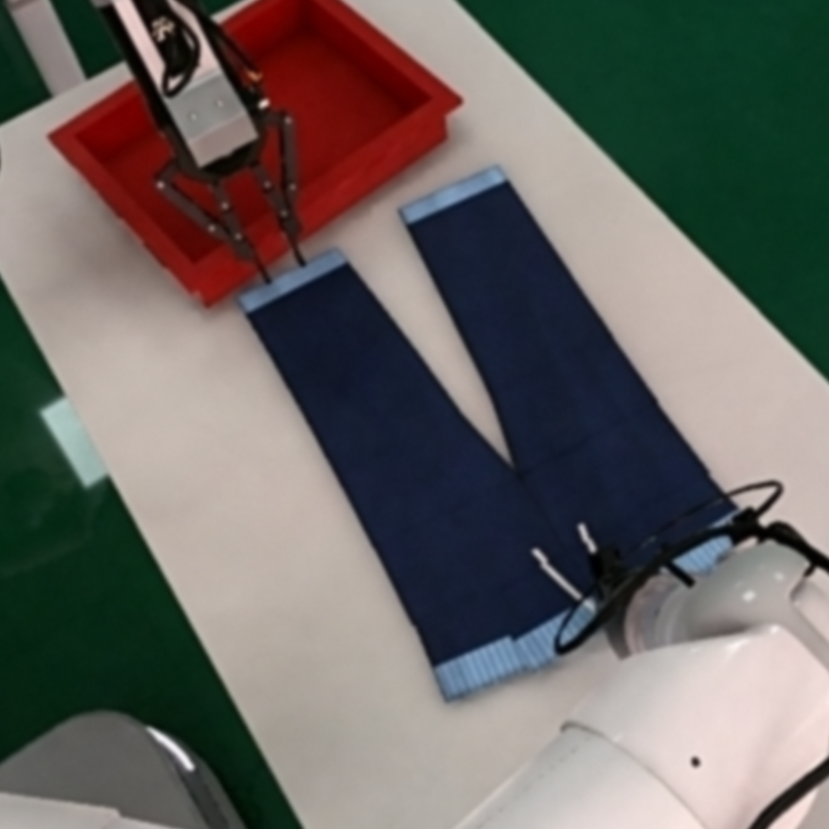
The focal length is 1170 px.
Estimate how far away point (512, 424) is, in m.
1.08
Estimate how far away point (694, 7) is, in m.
2.30
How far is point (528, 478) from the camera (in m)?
1.05
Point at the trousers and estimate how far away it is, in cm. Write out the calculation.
Position in the image: (514, 586)
Opposite edges: (350, 504), (625, 353)
Size in pixels = sqrt((625 - 350)**2 + (504 - 353)**2) = 314 px
Physical size ~ 29.3 cm
Depth = focal length * physical size / size in pixels = 1170 * 29.3 / 314 = 109.2 cm
